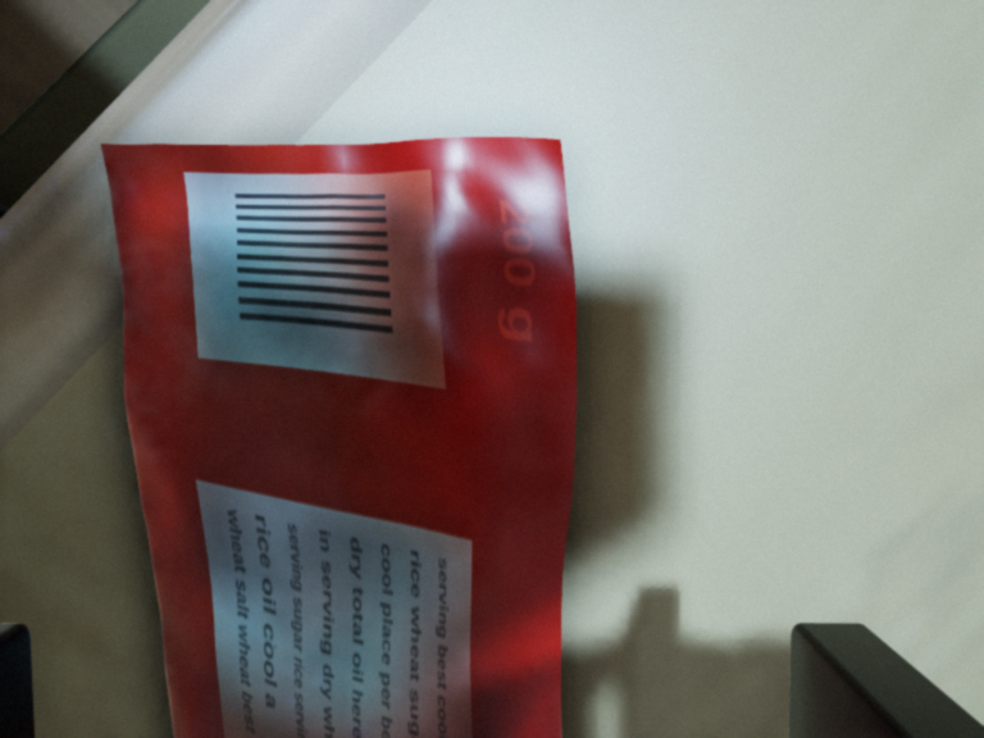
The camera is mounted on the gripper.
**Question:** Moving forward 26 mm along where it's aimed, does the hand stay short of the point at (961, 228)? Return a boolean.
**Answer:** True

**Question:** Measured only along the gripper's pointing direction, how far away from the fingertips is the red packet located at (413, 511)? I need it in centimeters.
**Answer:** 2.1 cm ahead.

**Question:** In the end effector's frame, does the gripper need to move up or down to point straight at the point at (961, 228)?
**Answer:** To aim directly at the point at (961, 228), the end effector must shift, in its own frame, up.

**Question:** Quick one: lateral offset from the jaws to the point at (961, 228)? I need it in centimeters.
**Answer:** Should be 9.0 cm to the right.

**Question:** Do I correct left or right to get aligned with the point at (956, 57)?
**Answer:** The answer is right.

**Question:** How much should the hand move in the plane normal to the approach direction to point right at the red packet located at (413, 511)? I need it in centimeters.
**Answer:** It's 0.3 cm to the left and 1.5 cm up in the gripper's frame.

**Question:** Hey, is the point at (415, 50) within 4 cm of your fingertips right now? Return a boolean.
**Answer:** False

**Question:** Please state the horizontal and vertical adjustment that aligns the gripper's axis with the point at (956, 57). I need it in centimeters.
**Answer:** The sideways and vertical offset from the gripper's axis to the point at (956, 57) is 8.8 cm to the right and 8.7 cm up.

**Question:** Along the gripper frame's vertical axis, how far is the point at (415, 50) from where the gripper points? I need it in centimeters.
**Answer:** The up/down move of the end effector in its own frame that lines it up with the point at (415, 50) is 8.6 cm up.

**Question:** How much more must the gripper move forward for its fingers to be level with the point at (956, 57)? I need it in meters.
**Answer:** Close to 0.049 m.

